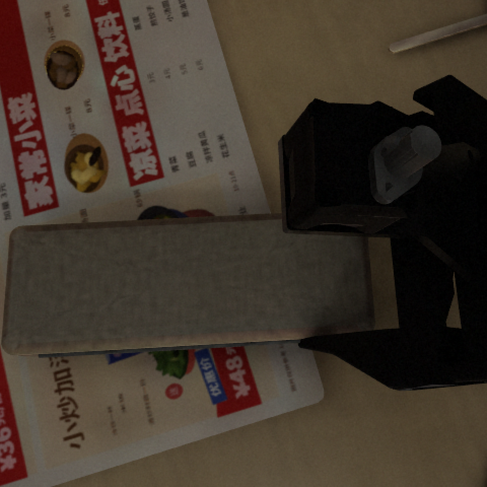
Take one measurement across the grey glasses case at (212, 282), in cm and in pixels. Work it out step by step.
True span ≈ 16.2 cm
Endpoints: (5, 293), (371, 274)
Span in the image = √((371 - 5)² + (293 - 274)²) = 366 px
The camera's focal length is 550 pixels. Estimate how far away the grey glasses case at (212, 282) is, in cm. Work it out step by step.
Distance from the camera = focal length × true span / span in the image = 550 × 16.2 / 366 = 24.3 cm
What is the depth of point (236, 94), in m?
0.33
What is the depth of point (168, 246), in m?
0.25
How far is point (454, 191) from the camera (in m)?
0.17
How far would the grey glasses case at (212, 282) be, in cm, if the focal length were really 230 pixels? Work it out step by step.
Distance from the camera = focal length × true span / span in the image = 230 × 16.2 / 366 = 10.2 cm
